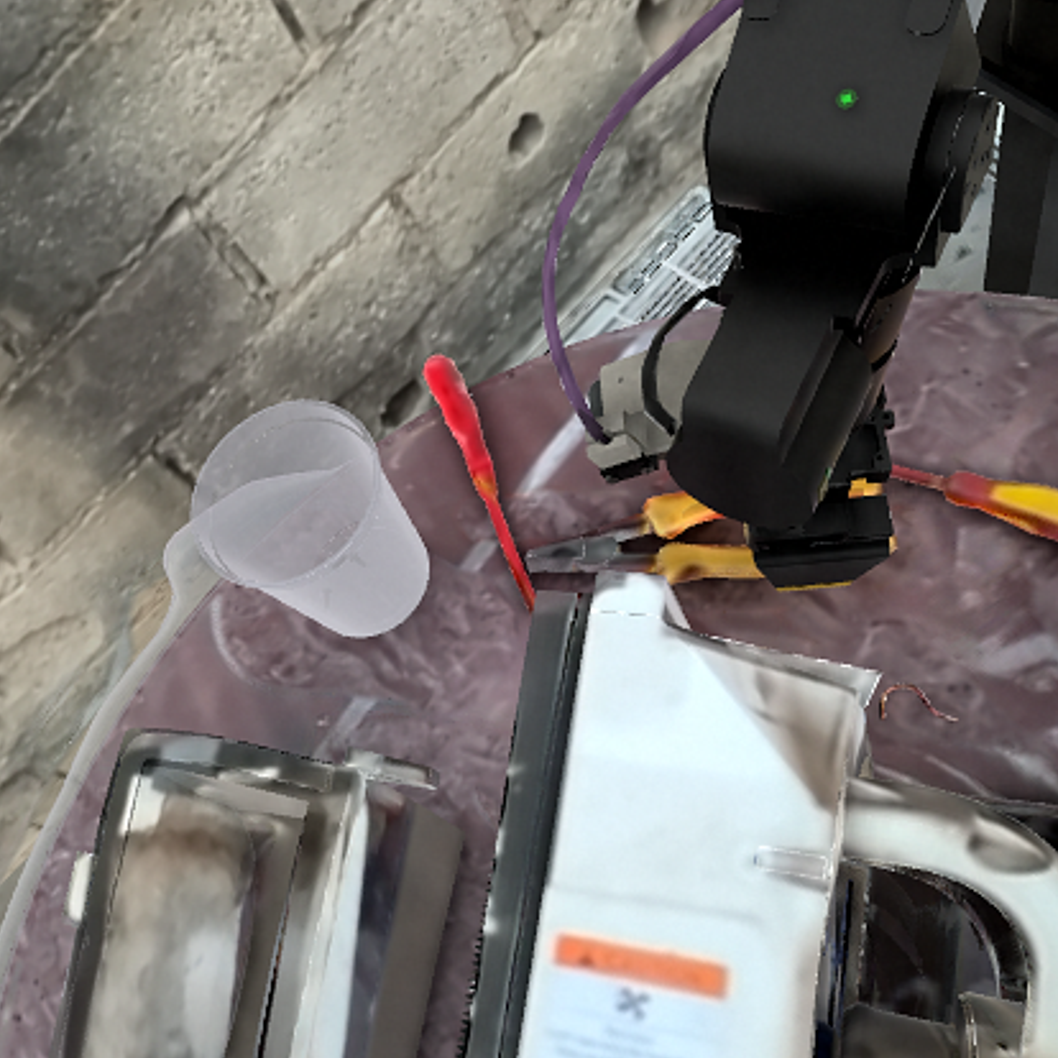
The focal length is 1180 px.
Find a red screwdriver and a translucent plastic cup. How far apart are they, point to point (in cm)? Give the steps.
Red screwdriver: pixel (479, 463), depth ≈ 75.6 cm
Translucent plastic cup: pixel (325, 527), depth ≈ 78.3 cm
Gap across the image ≈ 10.8 cm
Depth gap = 78.3 - 75.6 = 2.7 cm
Distance = sqrt(gap across the image^2 + depth gap^2) = sqrt(10.8^2 + 2.7^2) = 11.1 cm
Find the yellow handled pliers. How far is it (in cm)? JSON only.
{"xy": [668, 522], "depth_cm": 68.7}
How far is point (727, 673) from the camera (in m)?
0.36
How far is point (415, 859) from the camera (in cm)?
62.5
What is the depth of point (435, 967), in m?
0.66
